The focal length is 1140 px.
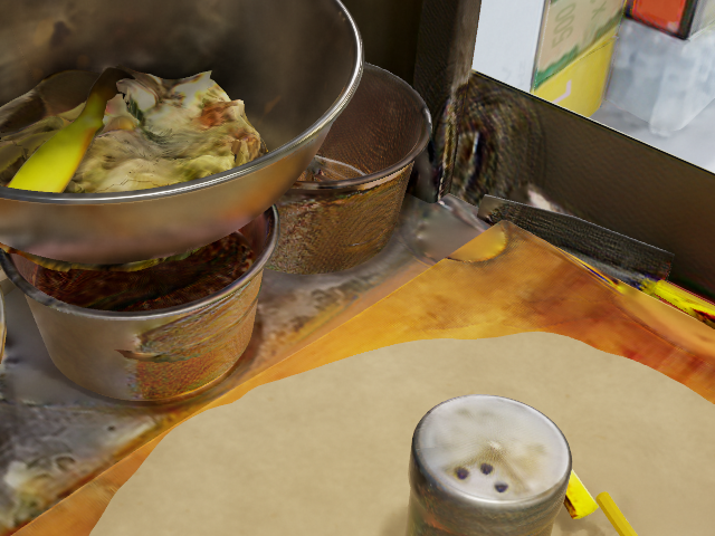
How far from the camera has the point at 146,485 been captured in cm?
58.3

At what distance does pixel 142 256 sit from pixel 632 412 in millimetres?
287

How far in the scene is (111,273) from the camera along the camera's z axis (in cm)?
65.9

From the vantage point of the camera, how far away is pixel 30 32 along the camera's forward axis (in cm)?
72.3

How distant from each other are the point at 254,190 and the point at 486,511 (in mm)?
212

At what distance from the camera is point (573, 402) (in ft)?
2.122

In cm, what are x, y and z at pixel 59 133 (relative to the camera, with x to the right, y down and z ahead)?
(-16.9, -7.6, 64.5)

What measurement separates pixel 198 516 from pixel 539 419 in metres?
0.190

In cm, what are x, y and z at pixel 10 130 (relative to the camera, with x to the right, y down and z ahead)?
(-20.8, -8.3, 68.2)

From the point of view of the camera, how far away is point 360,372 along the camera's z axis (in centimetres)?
65.6

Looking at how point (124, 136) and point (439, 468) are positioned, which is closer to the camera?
point (439, 468)

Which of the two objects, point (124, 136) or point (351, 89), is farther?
point (124, 136)

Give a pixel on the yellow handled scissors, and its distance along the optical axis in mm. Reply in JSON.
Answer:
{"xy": [580, 504], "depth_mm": 558}

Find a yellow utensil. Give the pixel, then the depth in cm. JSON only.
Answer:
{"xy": [57, 154], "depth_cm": 62.7}

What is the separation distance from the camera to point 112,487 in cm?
58.3

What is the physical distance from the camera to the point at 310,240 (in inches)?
28.56

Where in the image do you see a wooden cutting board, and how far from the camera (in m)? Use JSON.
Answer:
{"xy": [460, 295], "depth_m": 0.719}

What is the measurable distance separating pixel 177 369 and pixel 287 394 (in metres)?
0.063

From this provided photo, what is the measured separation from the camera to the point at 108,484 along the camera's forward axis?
58.4cm

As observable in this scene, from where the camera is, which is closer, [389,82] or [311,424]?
[311,424]
